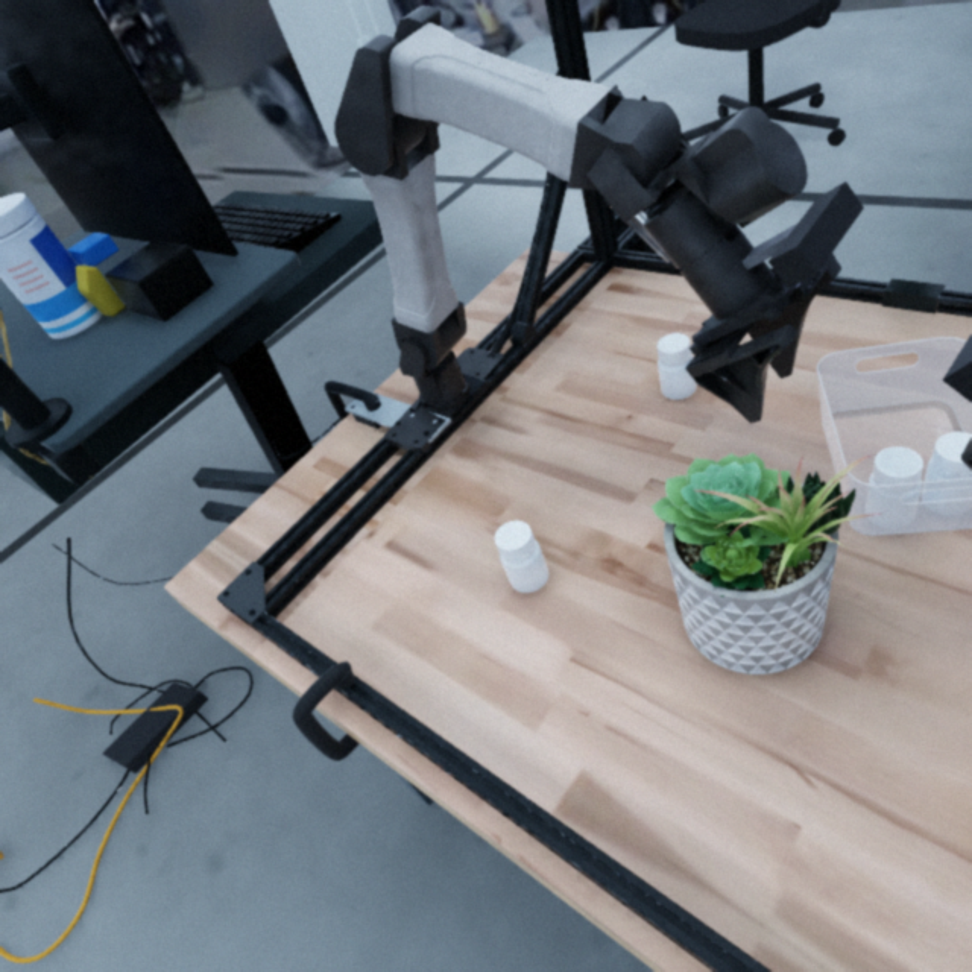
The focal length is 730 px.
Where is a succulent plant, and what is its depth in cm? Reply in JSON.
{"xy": [761, 586], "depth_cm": 53.8}
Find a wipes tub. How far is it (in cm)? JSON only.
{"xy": [56, 301], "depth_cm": 111.4}
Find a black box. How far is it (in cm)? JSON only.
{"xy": [183, 277], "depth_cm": 108.8}
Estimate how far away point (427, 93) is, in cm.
61.7
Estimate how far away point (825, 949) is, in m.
0.486
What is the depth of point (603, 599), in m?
0.724
